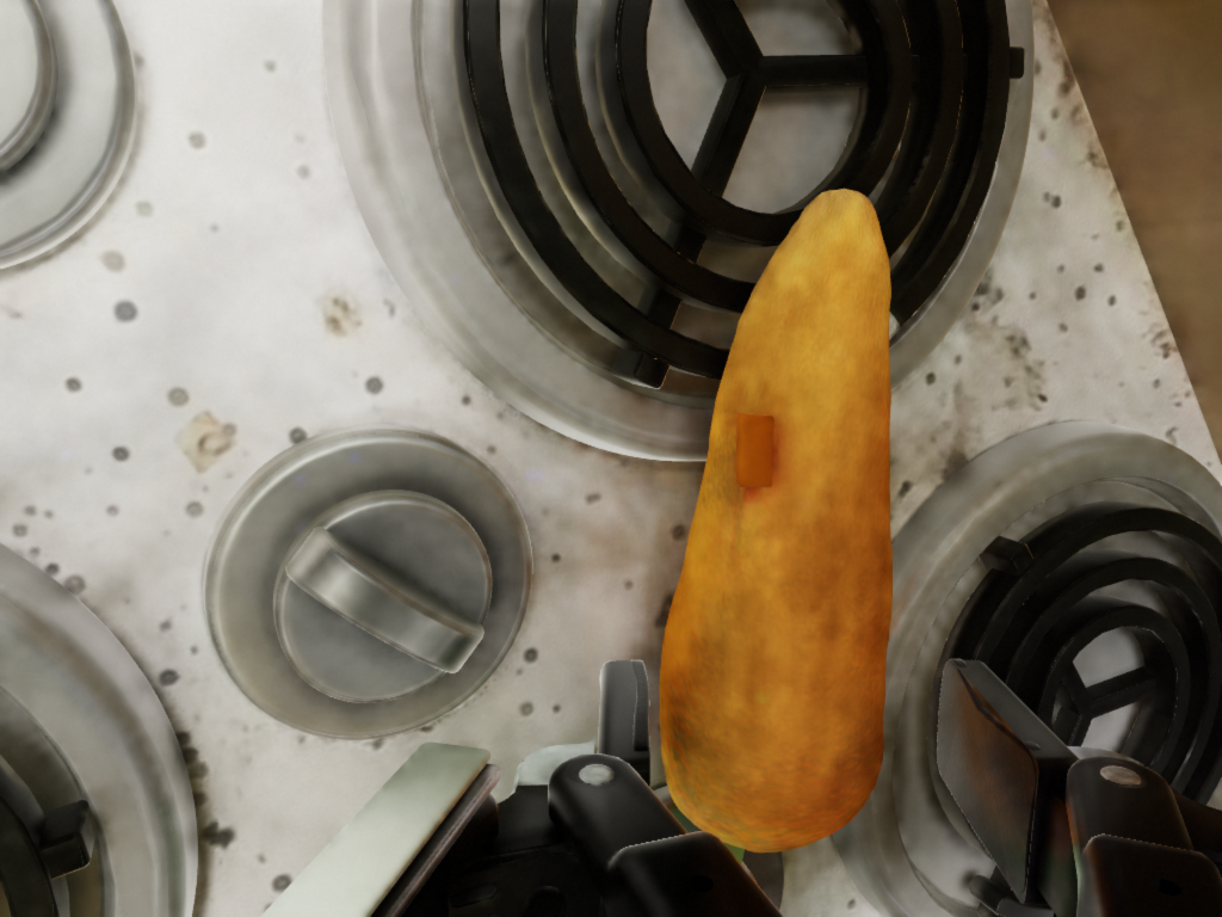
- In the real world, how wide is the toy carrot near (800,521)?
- 3.1 cm
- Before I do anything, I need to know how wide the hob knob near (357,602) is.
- 3.4 cm
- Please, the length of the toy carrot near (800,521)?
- 10.2 cm
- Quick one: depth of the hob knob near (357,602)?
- 13.2 cm
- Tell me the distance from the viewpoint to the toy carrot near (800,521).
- 13.3 cm
